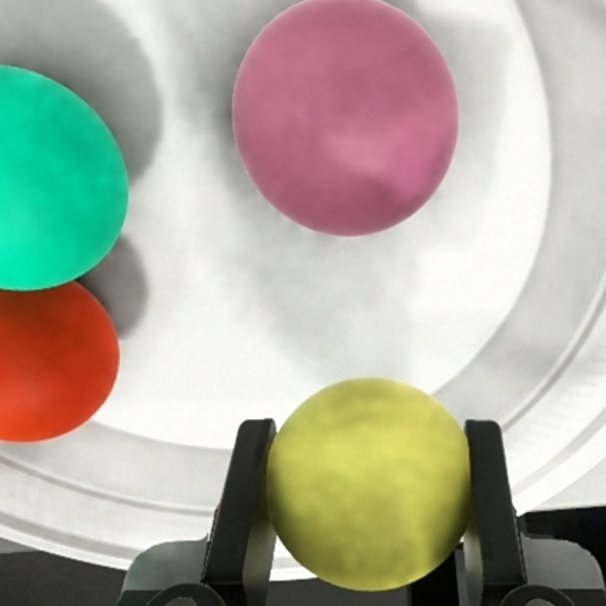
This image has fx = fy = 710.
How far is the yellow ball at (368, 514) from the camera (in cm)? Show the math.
True size ≈ 3.8 cm
Opposite edges: (368, 376), (368, 589)
Apparent size = 589 - 376 = 213 px
Depth = focal length × true size / apparent size = 710 × 3.8 / 213 = 12.7 cm
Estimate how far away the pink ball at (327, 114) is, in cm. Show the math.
True size ≈ 3.8 cm
Opposite edges: (232, 114), (459, 114)
Apparent size = 459 - 232 = 227 px
Depth = focal length × true size / apparent size = 710 × 3.8 / 227 = 11.9 cm
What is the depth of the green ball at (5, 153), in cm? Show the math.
True size ≈ 3.8 cm
Opposite edges: (5, 65), (5, 289)
Apparent size = 289 - 65 = 224 px
Depth = focal length × true size / apparent size = 710 × 3.8 / 224 = 12.0 cm
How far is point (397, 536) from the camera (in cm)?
11.7
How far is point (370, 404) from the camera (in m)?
0.122
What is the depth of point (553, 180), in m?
0.153
